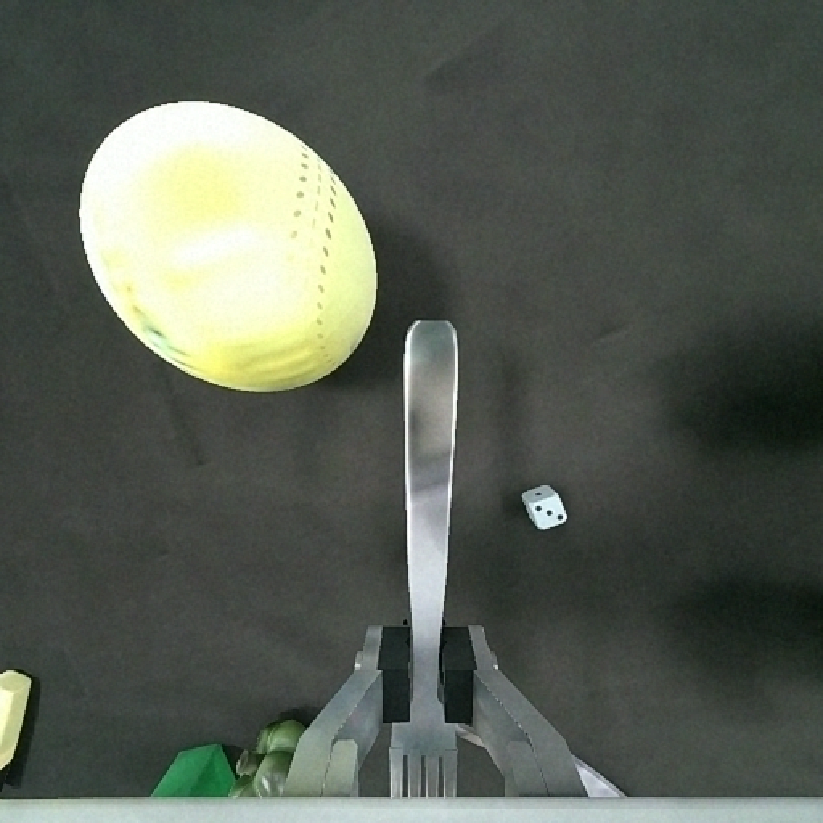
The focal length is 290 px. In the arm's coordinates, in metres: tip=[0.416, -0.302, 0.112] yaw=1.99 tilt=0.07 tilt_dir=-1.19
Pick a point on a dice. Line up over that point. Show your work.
Dice: at (552, 515)
Going straight down, the gripper lands at: (427, 534)
Offset right in the picture ≈ 0.065 m
Offset up in the picture ≈ 0.023 m
Picture right, in the arm's axes = (cos(yaw), sin(yaw)) = (cos(1.99), sin(1.99)) = (-0.407, 0.913)
Picture up, in the arm's axes = (-sin(yaw), cos(yaw)) = (-0.913, -0.407)
Move = offset right × picture right + offset up × picture up = 0.065 × (-0.407, 0.913) + 0.023 × (-0.913, -0.407) = (-0.047, 0.050) m
Goal = tip + move = (0.416, -0.302) + (-0.047, 0.050) = (0.369, -0.252) m
Length of the move = √((-0.047)² + 0.050²) = 0.069 m
Lined up before moving (within 0.02 m)? 0.069 ≥ 0.02, so no
